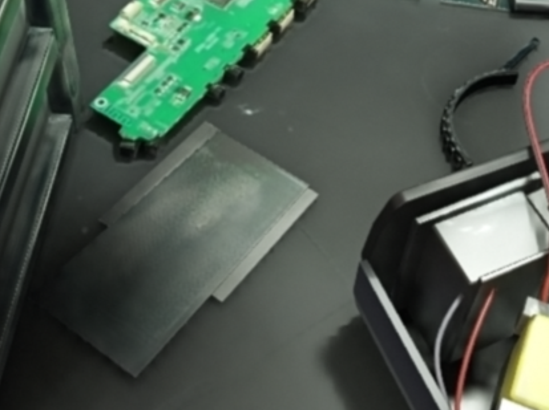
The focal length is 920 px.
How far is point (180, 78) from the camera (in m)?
0.378
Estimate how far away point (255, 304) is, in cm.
33.0
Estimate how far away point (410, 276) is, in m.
0.305
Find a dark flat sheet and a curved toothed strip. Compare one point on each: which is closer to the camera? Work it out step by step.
Dark flat sheet: at (130, 275), depth ≈ 32.9 cm
Curved toothed strip: at (453, 150), depth ≈ 37.4 cm
Compare the depths: 32.9 < 37.4
Closer: dark flat sheet
